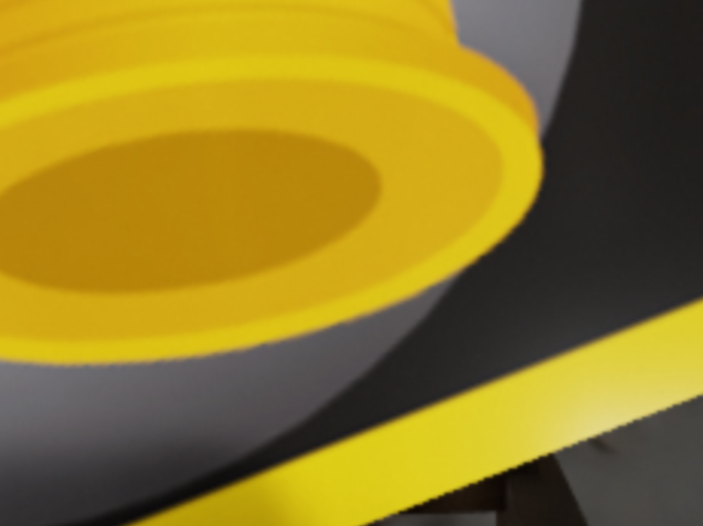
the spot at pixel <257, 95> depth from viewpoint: 10cm.
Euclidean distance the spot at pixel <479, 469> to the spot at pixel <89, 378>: 3cm.
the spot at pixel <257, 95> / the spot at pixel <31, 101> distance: 2cm.
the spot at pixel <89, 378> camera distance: 10cm.
